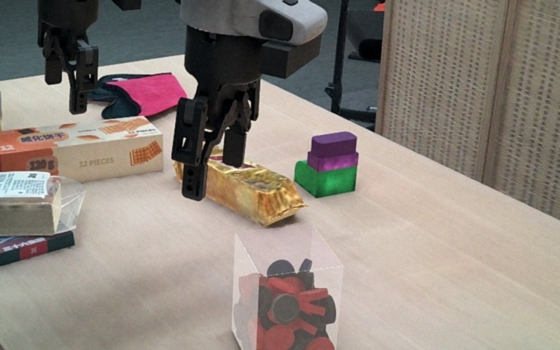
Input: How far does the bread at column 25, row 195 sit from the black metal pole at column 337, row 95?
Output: 135.8 centimeters.
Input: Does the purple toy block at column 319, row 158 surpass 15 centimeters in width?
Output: Nope.
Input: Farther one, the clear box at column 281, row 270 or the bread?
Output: The bread.
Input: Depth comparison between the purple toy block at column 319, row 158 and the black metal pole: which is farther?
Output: The black metal pole.
